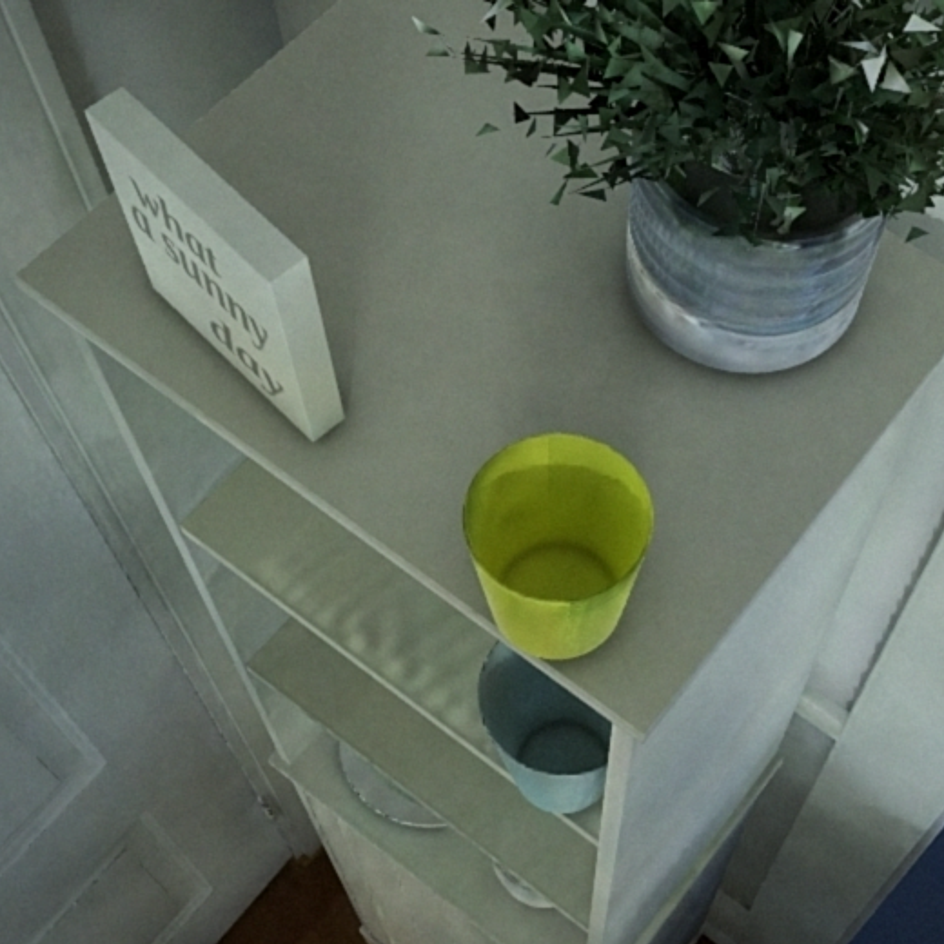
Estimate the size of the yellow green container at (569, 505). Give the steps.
True size ≈ 9.6 cm
Edges: (528, 437), (602, 640)
Size in pixels = √((602 - 528)² + (640 - 437)²) = 216 px
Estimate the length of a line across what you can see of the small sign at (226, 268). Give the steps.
True size ≈ 14.1 cm
Edges: (96, 142), (335, 374)
Size in pixels = √((335 - 96)² + (374 - 142)²) = 333 px
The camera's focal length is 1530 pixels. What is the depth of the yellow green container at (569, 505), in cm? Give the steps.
Depth = focal length × true size / size in pixels = 1530 × 9.6 / 216 = 68.0 cm
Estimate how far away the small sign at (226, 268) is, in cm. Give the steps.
Depth = focal length × true size / size in pixels = 1530 × 14.1 / 333 = 64.8 cm
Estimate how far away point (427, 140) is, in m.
0.81
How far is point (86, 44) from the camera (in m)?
0.96
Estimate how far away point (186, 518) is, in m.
1.00
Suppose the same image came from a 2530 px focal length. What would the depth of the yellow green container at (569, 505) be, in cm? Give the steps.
Depth = focal length × true size / size in pixels = 2530 × 9.6 / 216 = 112.4 cm
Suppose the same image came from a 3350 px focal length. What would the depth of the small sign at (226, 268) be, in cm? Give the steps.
Depth = focal length × true size / size in pixels = 3350 × 14.1 / 333 = 141.8 cm
